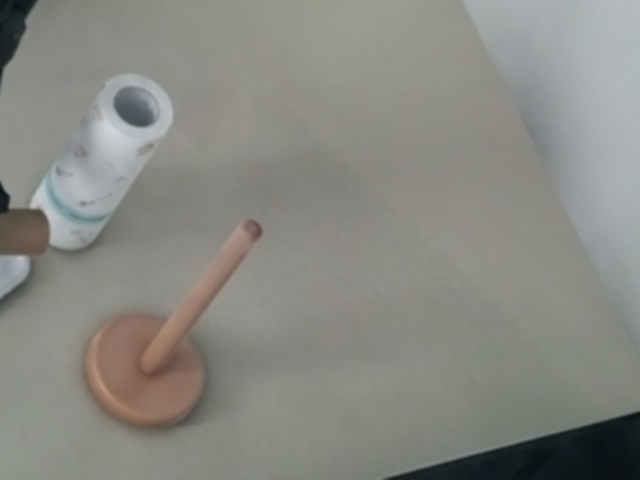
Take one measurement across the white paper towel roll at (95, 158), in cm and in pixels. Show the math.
Physical span ~ 8.1 cm
Opposite edges: (68, 140), (132, 183)
Span in the image = sqrt((132 - 68)**2 + (183 - 140)**2) = 77 px
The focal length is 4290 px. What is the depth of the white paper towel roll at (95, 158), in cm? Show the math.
Distance from the camera = focal length * physical span / span in the image = 4290 * 8.1 / 77 = 451.3 cm
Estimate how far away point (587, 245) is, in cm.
489.9
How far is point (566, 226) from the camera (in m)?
4.911
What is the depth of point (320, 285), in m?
4.736
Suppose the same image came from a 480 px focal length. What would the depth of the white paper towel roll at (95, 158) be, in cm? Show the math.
Distance from the camera = focal length * physical span / span in the image = 480 * 8.1 / 77 = 50.5 cm
